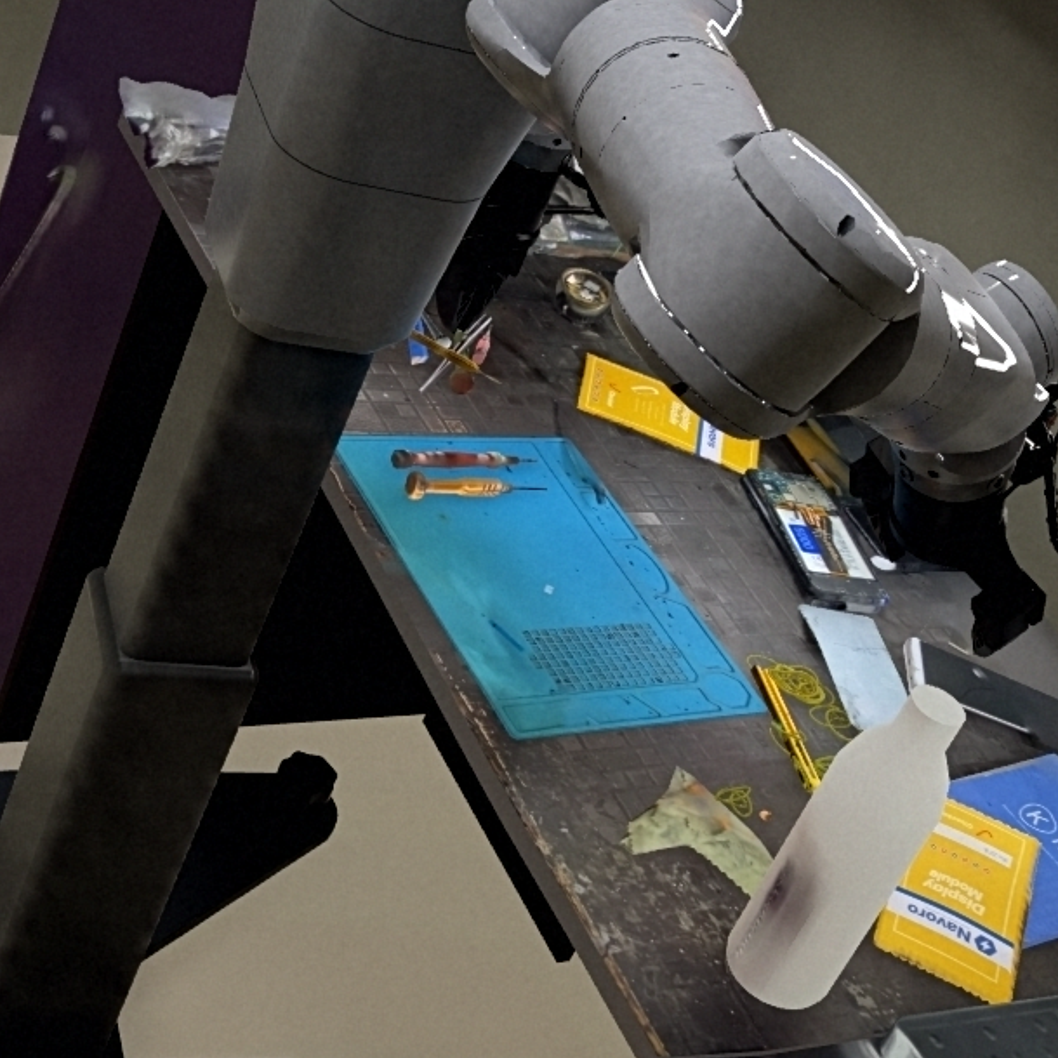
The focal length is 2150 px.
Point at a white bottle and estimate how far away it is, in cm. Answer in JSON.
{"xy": [860, 845], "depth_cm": 126.0}
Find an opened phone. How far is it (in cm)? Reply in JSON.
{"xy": [824, 529], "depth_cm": 180.0}
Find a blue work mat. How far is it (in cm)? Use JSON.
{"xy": [582, 659], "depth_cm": 154.4}
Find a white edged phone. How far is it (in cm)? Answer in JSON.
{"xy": [992, 692], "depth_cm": 170.9}
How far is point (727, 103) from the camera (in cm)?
97.7
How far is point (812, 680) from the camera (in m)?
1.62
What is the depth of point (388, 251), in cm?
137.7
